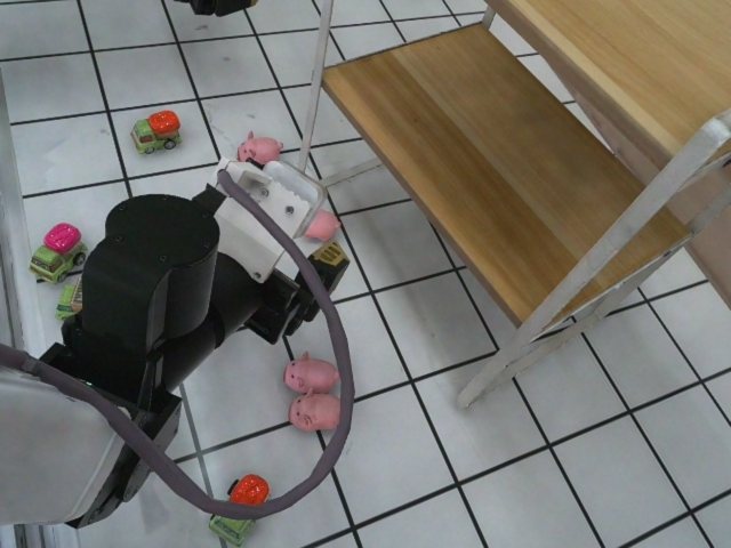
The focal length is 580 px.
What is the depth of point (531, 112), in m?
0.536
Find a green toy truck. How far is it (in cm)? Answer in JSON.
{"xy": [149, 133], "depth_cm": 61.0}
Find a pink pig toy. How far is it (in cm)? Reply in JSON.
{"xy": [322, 381], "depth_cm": 51.1}
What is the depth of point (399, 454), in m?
0.515
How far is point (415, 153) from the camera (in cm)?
48.2
